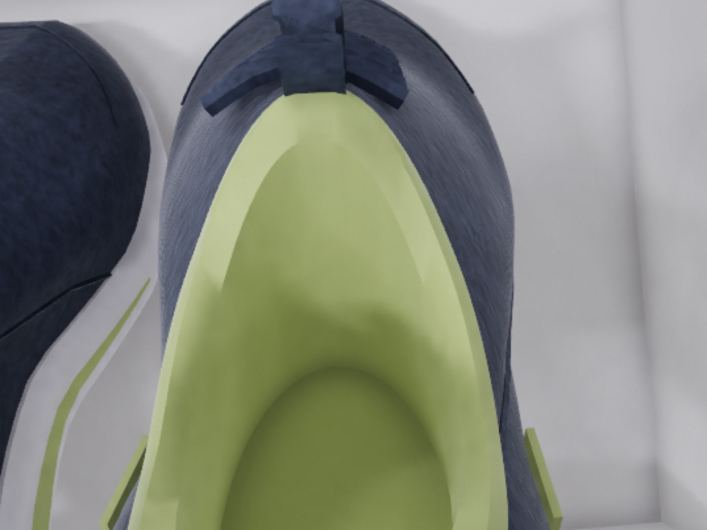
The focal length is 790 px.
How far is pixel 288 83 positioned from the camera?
125mm

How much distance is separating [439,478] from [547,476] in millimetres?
41

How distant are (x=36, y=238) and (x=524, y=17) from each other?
19.8 cm

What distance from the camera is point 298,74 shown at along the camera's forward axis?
122 millimetres

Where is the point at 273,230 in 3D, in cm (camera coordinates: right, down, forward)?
(-1.4, -0.6, 13.9)

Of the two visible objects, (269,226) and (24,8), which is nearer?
(269,226)

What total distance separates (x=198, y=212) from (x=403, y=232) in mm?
40

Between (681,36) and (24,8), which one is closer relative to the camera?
(681,36)

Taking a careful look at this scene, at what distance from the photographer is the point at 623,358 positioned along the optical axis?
0.976 ft

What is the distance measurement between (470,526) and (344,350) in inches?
3.44

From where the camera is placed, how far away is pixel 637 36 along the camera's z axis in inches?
11.32

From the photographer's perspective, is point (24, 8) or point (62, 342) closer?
point (62, 342)

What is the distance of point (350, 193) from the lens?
0.135m

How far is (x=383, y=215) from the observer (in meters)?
0.133

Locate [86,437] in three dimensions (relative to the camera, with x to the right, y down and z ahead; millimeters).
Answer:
(-100, 64, 290)

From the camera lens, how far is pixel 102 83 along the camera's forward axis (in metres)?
0.244

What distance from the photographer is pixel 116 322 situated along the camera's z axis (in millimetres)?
233
